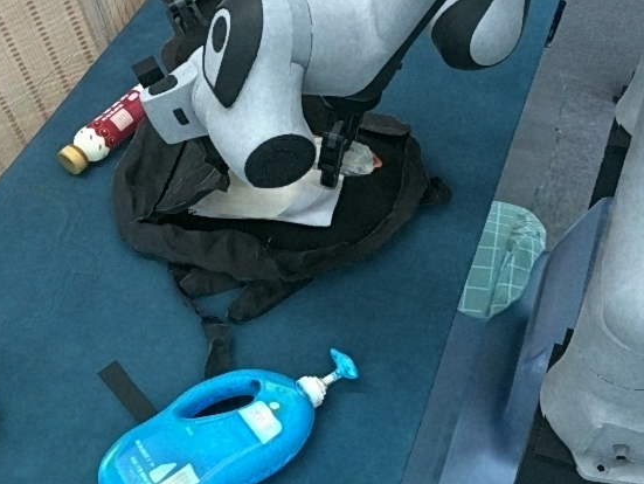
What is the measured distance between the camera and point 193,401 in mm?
912

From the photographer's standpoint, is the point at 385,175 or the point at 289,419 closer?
the point at 289,419

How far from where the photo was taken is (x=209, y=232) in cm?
108.2

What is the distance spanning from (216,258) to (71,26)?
60.4 centimetres

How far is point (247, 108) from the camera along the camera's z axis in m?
0.72

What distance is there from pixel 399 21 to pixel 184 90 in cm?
24.0

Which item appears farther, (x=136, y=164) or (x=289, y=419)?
(x=136, y=164)

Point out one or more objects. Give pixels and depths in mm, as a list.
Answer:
- black backpack [373, 208]: 1107 mm

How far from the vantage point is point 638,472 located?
840 millimetres

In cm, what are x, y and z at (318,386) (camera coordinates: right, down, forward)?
(-0.3, 16.4, 91.2)

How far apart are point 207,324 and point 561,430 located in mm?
446

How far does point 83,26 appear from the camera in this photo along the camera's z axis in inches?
56.25

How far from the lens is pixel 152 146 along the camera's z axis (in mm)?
1192

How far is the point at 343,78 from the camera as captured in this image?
2.441ft

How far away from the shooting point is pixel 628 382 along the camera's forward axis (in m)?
0.75

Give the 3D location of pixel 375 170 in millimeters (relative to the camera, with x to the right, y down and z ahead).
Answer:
(78, -103, 1145)

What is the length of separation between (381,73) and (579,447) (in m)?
0.45
